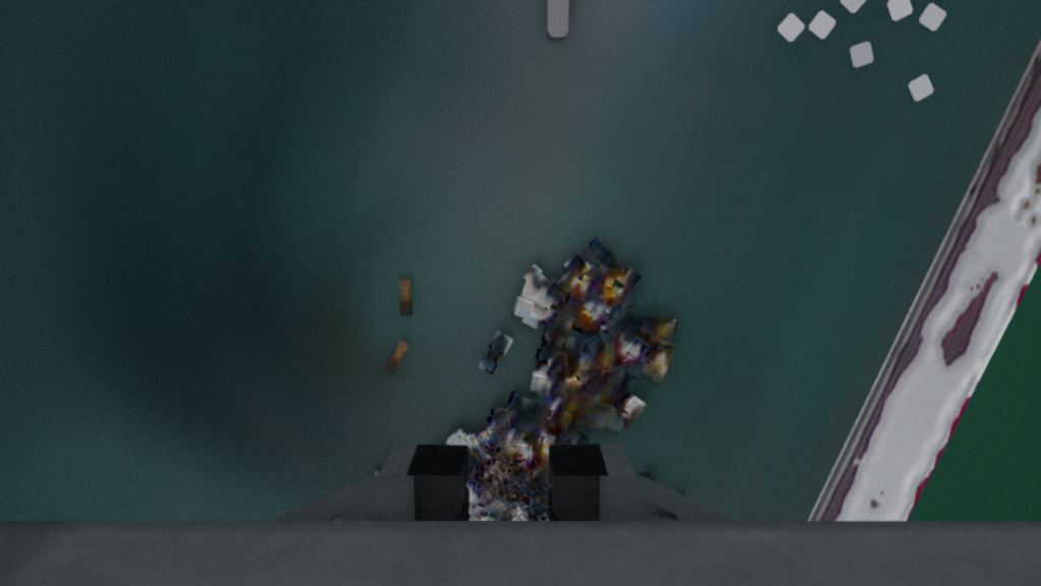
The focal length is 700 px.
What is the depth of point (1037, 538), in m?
0.08
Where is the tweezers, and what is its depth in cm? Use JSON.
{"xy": [554, 12], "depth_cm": 30.1}
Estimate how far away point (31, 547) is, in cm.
7.9
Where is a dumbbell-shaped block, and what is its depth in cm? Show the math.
Location: (488, 364)
Edge pixels: (485, 371), (505, 334)
Apparent size = √((505 − 485)² + (371 − 334)²) = 42 px
Physical size ≈ 2.1 cm
Distance = focal length × physical size ÷ apparent size = 700 × 2.1 ÷ 42 = 35.0 cm
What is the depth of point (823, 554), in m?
0.08
